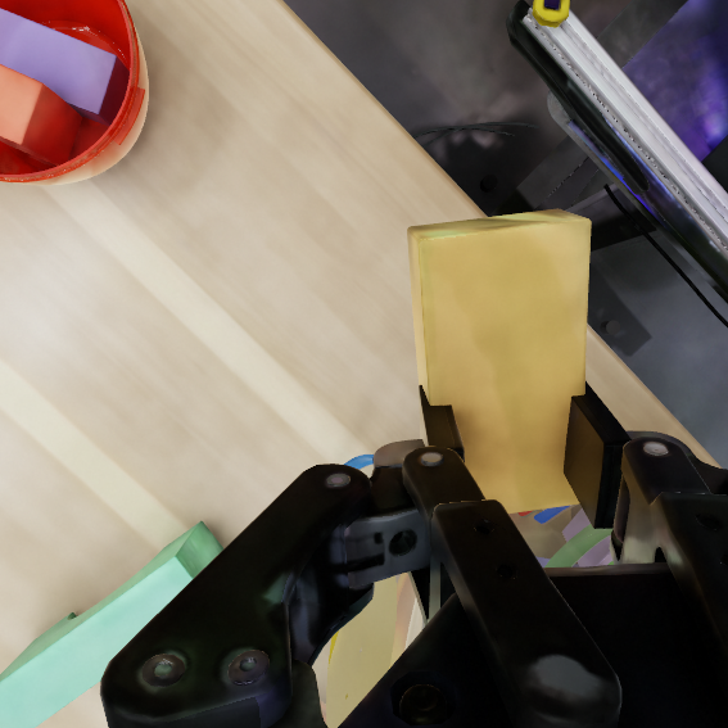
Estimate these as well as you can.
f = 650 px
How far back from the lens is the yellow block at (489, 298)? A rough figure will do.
14 cm
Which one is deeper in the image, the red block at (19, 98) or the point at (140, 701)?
the red block at (19, 98)
